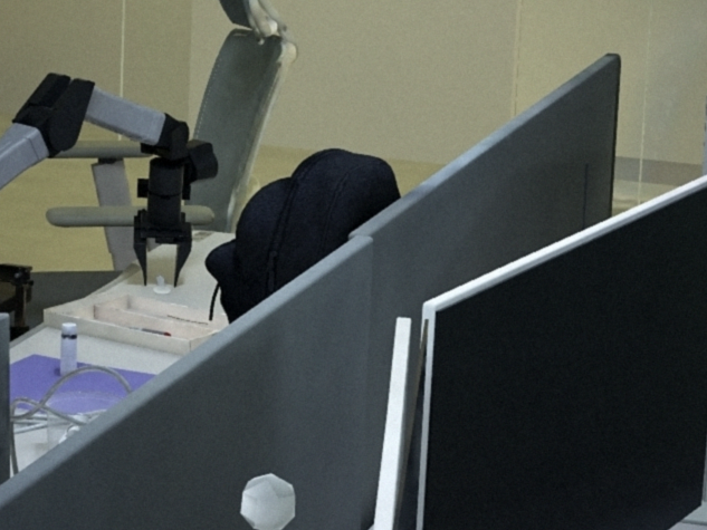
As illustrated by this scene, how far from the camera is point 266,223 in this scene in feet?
12.289

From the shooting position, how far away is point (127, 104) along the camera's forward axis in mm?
4819

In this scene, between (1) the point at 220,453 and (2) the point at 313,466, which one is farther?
(2) the point at 313,466

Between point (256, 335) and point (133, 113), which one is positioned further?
point (133, 113)

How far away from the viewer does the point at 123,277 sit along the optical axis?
5040 millimetres

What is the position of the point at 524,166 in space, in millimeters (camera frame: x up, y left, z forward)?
(147, -256, 4448)

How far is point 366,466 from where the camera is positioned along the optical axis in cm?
374.4

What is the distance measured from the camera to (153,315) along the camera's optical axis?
4.775 m

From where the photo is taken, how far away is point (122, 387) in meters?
4.352

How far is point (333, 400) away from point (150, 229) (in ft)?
4.840

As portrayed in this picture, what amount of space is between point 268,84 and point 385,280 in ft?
6.837

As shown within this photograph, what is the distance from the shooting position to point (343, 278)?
3504 mm

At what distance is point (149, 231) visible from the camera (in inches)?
194.39

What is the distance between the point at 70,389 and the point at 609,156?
3.933 feet

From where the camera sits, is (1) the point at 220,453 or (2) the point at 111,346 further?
(2) the point at 111,346

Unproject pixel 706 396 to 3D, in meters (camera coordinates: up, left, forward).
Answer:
(-0.140, -0.374, 3.148)

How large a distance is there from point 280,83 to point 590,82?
1.067 m
